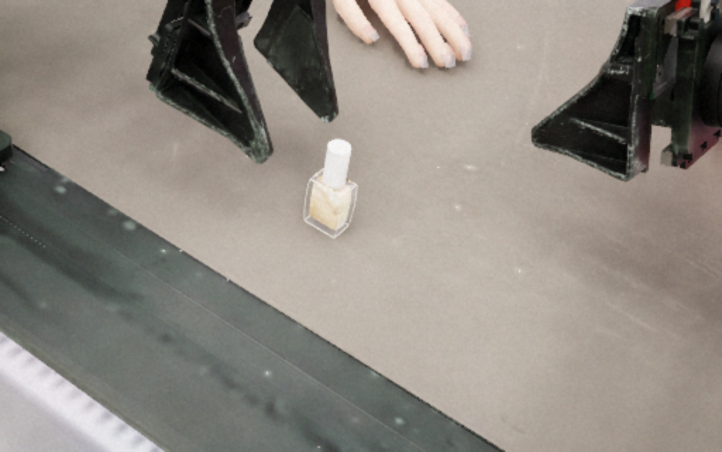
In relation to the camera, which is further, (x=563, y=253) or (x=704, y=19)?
(x=563, y=253)

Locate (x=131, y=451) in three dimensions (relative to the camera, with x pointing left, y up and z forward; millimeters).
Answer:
(115, -113, 426)

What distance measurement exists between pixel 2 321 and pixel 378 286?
0.728ft

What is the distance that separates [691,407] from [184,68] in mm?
363

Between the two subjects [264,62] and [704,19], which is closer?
[704,19]

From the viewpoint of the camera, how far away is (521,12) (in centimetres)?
84.2

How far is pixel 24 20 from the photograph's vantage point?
0.697 metres

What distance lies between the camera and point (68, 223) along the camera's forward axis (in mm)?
534

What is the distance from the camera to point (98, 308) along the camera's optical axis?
0.487 meters

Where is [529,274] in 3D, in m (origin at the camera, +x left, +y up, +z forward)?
(-0.113, -0.033, 0.569)

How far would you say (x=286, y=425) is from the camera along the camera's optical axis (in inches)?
17.72

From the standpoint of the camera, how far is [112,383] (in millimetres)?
450

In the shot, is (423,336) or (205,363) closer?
(205,363)

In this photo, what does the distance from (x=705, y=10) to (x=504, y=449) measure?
0.851 feet

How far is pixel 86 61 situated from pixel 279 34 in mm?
200

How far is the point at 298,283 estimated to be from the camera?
1.742ft

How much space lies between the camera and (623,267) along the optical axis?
588 mm
